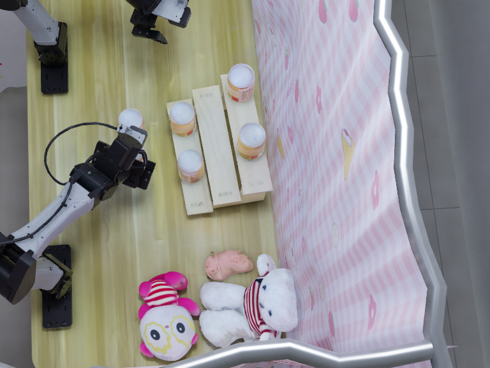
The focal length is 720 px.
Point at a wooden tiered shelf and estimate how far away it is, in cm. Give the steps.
Position in the image: (244, 114)
Edge pixels: (206, 87), (230, 205)
Size in pixels = √((230 - 206)² + (205 - 87)²) = 120 px
Physical size ≈ 30.9 cm
Distance = focal length · physical size / size in pixels = 720 · 30.9 / 120 = 185.4 cm
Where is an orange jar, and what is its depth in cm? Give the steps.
Position in the image: (187, 162)
Edge pixels: (177, 166), (203, 166)
Size in pixels = 203 - 177 = 26 px
Physical size ≈ 6.3 cm
Distance = focal length · physical size / size in pixels = 720 · 6.3 / 26 = 174.5 cm
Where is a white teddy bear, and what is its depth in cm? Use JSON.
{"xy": [226, 314], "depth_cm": 172.9}
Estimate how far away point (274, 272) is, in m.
1.649
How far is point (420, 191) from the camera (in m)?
2.651
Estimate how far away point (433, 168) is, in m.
2.676
